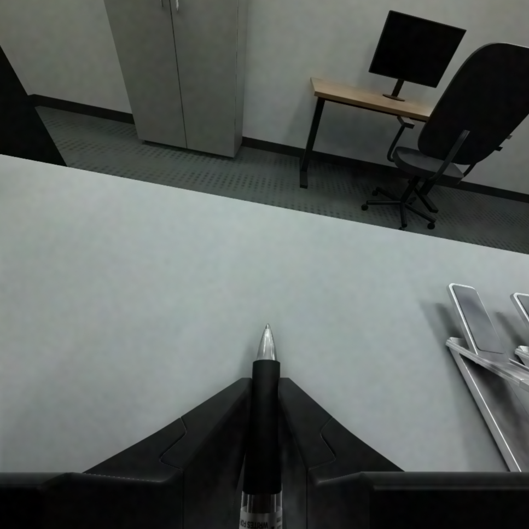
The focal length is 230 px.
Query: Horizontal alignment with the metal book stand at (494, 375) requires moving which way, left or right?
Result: right
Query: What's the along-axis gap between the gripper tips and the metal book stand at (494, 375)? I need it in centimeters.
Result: 3.2 cm
